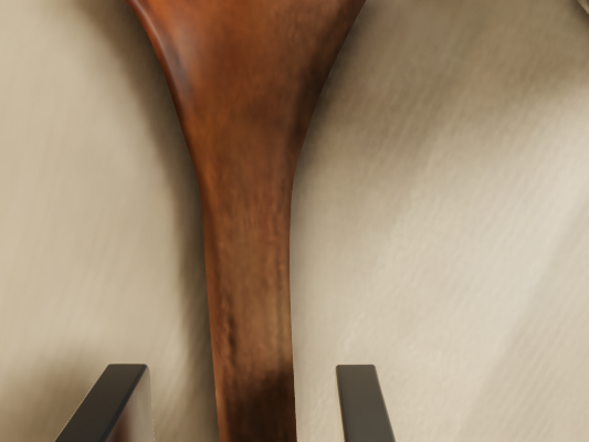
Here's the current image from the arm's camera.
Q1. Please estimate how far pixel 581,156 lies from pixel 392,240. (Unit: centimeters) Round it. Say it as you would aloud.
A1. Four centimetres

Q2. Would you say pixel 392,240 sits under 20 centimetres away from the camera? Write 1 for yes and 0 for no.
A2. 1

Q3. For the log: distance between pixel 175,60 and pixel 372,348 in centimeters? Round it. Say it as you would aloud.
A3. Seven centimetres

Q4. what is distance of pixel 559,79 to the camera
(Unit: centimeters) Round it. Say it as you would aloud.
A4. Twelve centimetres

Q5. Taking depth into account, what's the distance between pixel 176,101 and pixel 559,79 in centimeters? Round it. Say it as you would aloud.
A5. Seven centimetres

